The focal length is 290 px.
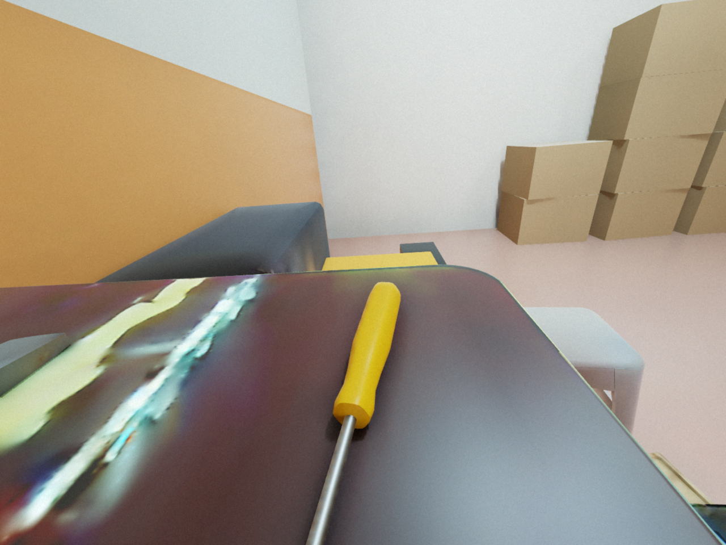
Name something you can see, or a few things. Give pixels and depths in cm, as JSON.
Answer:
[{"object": "dark grey block", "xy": [19, 359], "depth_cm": 11.6}]

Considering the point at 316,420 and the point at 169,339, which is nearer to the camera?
the point at 316,420

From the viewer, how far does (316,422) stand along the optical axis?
3.54 inches

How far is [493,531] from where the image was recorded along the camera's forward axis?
62mm

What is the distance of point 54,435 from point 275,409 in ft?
0.231

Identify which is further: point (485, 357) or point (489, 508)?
point (485, 357)

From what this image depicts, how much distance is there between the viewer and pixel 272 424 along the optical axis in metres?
0.091

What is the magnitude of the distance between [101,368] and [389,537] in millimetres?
130

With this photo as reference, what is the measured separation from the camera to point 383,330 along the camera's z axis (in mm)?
110

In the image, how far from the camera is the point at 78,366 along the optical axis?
0.405 feet

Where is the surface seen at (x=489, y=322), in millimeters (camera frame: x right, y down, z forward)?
(57, 22, 129)

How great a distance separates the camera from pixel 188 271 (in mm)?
441

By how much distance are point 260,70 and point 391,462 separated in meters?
1.528

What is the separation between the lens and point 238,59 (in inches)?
40.29

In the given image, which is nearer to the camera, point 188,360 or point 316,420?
point 316,420

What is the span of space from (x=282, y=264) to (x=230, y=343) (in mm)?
367

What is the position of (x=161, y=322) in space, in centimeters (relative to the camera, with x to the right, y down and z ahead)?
(-10.5, 2.6, 15.1)

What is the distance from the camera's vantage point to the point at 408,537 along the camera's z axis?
0.063m
